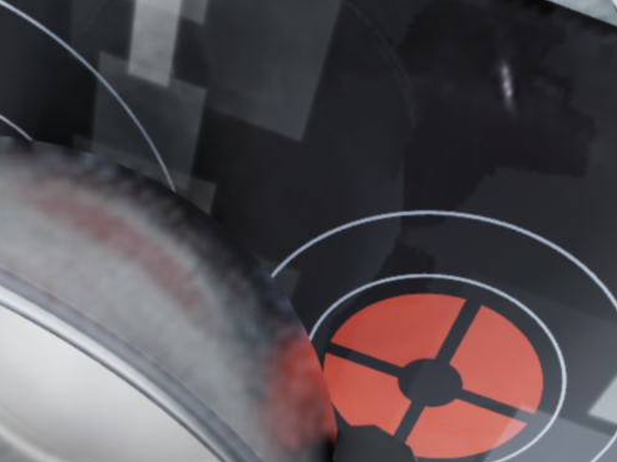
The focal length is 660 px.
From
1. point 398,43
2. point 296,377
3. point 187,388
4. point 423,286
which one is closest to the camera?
point 187,388

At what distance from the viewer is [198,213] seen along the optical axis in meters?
0.098

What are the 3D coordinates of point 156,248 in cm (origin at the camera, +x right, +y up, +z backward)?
(-1.8, -0.2, -8.0)

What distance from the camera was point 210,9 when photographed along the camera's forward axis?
121mm

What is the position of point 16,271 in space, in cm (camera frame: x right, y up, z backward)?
(-2.8, -0.4, -6.5)

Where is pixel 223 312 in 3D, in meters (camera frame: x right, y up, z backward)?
(-0.010, -0.010, -0.080)

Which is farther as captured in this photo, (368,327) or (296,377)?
(368,327)

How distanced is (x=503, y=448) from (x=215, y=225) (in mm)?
101

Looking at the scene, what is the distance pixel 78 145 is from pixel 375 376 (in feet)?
0.273

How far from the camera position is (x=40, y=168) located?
0.084 meters

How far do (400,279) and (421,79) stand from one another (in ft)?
0.141

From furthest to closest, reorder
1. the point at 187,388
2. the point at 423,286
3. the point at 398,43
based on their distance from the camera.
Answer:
the point at 423,286
the point at 398,43
the point at 187,388

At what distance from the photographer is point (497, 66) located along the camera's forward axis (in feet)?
0.375

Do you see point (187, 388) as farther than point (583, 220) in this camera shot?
No

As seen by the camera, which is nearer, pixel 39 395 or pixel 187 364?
pixel 187 364

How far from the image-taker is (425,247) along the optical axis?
135mm

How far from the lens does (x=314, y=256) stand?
0.142m

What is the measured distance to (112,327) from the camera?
0.216 ft

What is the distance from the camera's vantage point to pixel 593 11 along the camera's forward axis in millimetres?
107

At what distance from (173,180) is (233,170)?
0.045 ft

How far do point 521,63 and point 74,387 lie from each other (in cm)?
10.7

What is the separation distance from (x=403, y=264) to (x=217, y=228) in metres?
0.052

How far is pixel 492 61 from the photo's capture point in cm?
11.4
